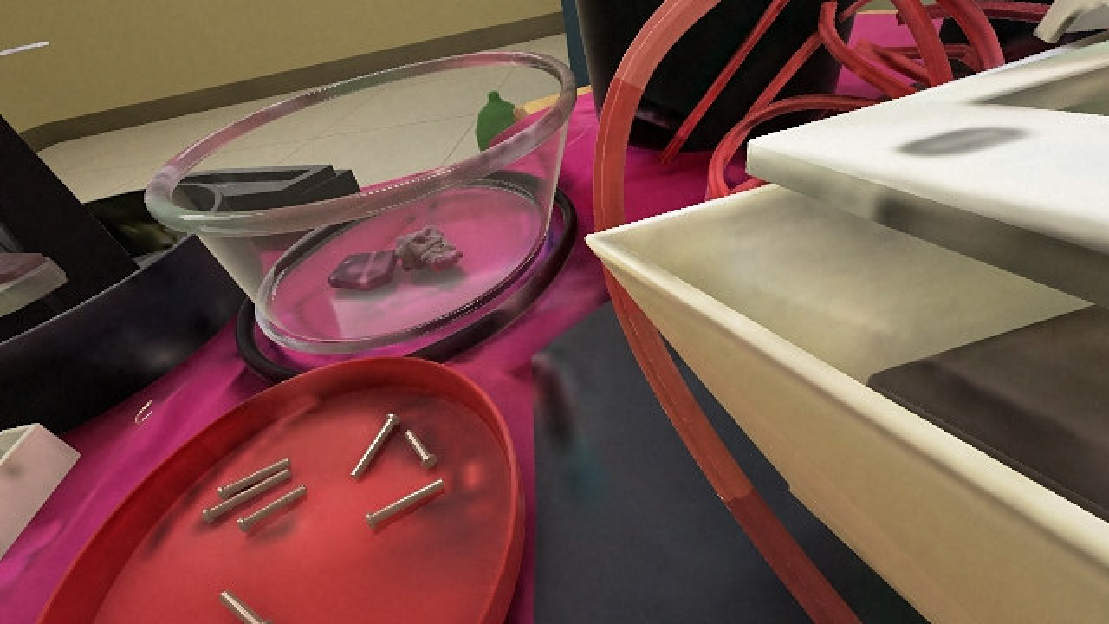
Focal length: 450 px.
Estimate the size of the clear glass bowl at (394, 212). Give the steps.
Actual span ≈ 11.7 cm
Opposite edges: (220, 262), (564, 147)
Span in the image = √((564 − 220)² + (262 − 147)²) = 363 px
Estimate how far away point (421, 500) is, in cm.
11.5
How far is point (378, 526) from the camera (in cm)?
11.2
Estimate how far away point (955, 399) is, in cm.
5.4
